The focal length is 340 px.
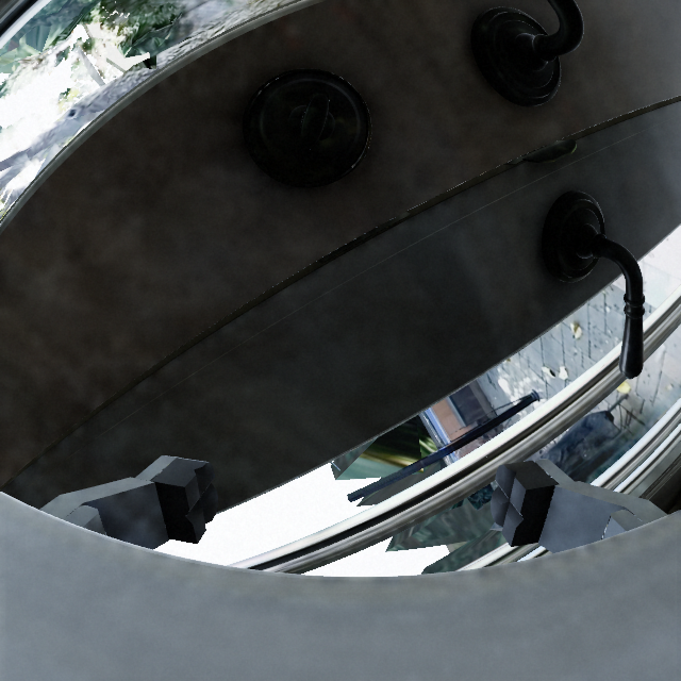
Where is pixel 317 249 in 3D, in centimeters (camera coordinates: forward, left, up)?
(17.3, 1.2, 4.7)

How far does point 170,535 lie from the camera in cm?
7.1

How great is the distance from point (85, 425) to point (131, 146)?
0.593 ft

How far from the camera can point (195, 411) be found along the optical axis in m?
0.202

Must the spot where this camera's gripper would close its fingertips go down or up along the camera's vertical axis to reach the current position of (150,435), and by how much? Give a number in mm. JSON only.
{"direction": "down", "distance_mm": 24}

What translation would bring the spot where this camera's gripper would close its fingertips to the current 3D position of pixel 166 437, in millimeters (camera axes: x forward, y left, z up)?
(119, 121, -25)

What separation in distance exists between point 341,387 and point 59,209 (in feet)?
0.651

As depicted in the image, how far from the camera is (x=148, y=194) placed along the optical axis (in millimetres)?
141

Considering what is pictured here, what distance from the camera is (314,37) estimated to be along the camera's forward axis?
4.82 inches

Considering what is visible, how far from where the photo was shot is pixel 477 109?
153 millimetres

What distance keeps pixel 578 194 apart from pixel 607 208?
47 millimetres

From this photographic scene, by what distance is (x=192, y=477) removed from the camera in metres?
0.073

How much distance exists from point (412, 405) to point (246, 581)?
21.3cm

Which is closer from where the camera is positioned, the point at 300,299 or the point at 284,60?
the point at 284,60

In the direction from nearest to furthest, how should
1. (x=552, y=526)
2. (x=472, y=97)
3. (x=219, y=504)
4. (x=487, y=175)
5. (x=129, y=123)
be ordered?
(x=552, y=526), (x=129, y=123), (x=472, y=97), (x=487, y=175), (x=219, y=504)

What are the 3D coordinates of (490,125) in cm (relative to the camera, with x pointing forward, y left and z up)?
(15.8, -8.6, 12.3)

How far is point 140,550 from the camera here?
3.6cm

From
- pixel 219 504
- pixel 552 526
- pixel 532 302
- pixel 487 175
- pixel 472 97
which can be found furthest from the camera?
pixel 219 504

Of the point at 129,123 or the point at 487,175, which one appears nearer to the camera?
the point at 129,123

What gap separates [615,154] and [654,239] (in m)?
0.111

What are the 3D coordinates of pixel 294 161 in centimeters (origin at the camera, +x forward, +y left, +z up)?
(13.9, 2.1, 8.0)

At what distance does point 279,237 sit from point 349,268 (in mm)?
41

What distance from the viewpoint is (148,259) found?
15.5cm

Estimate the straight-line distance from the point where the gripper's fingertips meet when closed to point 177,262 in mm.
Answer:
139

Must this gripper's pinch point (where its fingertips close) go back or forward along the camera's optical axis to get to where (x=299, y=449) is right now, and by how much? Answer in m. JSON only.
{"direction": "forward", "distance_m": 0.146}

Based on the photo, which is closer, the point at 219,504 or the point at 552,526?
the point at 552,526

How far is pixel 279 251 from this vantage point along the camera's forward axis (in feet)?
0.555
